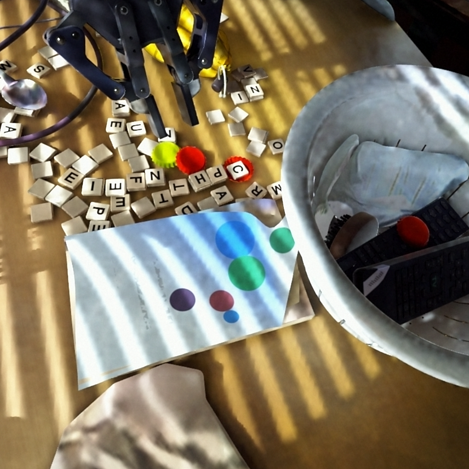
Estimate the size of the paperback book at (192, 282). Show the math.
Physical size ≈ 19.5 cm
Edges: (71, 313), (296, 256)
Apparent size = √((296 − 71)² + (313 − 256)²) = 232 px
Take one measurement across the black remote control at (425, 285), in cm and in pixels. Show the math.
Physical size ≈ 5.3 cm
Edges: (416, 251), (433, 310)
Apparent size = √((433 − 416)² + (310 − 251)²) = 61 px
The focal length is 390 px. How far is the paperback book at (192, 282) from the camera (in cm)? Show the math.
Distance = focal length × physical size / apparent size = 390 × 19.5 / 232 = 32.8 cm
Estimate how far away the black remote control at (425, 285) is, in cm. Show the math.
Distance = focal length × physical size / apparent size = 390 × 5.3 / 61 = 33.9 cm
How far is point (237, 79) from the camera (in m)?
0.518
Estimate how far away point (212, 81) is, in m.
0.511
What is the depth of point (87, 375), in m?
0.305
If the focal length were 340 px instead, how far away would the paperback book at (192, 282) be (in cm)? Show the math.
Distance = focal length × physical size / apparent size = 340 × 19.5 / 232 = 28.6 cm
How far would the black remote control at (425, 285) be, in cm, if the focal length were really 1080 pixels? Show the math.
Distance = focal length × physical size / apparent size = 1080 × 5.3 / 61 = 93.8 cm
